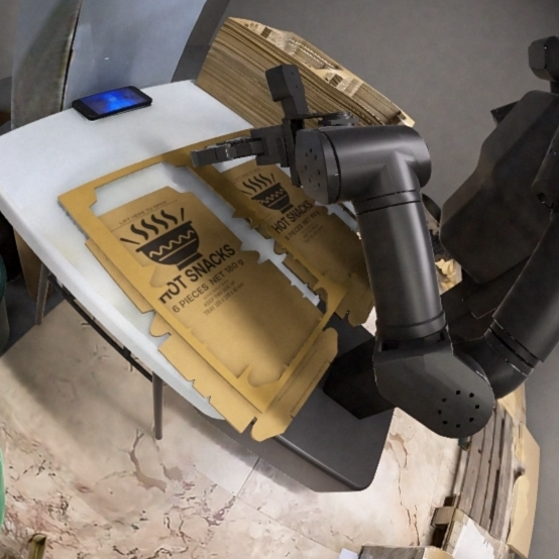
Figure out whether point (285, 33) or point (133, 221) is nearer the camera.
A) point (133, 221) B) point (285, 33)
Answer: A) point (133, 221)
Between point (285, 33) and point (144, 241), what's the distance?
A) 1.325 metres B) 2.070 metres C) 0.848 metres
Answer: C) 0.848 metres
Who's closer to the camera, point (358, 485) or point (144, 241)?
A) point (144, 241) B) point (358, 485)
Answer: A) point (144, 241)
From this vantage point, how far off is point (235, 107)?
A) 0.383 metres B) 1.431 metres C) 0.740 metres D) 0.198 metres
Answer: C) 0.740 metres
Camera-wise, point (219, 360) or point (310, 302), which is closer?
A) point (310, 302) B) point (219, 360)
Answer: B) point (219, 360)
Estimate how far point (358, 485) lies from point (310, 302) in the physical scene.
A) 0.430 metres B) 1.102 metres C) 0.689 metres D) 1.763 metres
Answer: C) 0.689 metres
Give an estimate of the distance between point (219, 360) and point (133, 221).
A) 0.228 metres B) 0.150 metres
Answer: A) 0.228 metres
